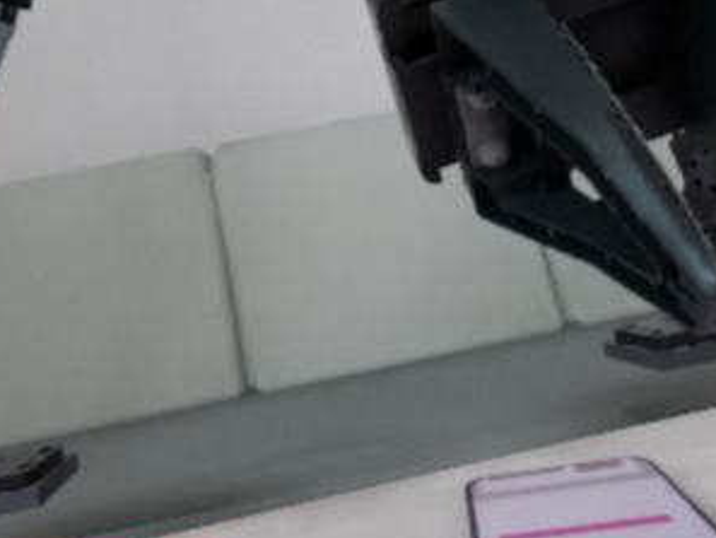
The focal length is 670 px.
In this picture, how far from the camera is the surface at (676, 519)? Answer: Depth: 23.0 centimeters.
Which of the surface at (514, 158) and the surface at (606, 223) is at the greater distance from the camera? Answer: the surface at (514, 158)
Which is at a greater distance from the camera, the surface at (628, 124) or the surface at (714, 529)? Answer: The surface at (714, 529) sits farther back.
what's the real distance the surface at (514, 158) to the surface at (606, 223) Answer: ~3.4 centimeters
